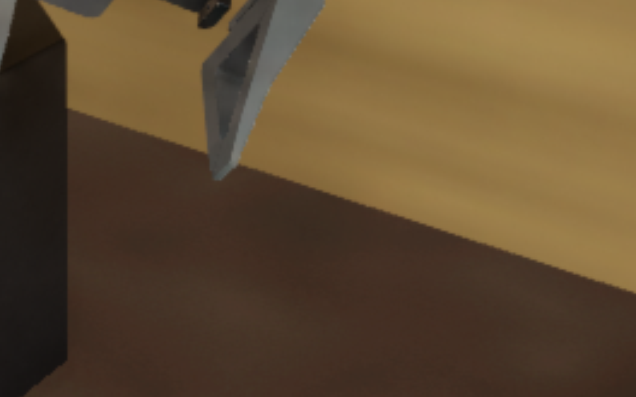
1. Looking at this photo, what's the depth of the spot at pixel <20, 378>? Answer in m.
1.041 m
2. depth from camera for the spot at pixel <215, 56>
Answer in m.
0.710 m
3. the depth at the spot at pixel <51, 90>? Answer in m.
1.002 m
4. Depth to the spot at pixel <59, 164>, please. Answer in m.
1.028 m
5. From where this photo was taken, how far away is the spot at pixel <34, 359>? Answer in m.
1.052 m
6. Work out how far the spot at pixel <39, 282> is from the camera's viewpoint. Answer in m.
1.037 m
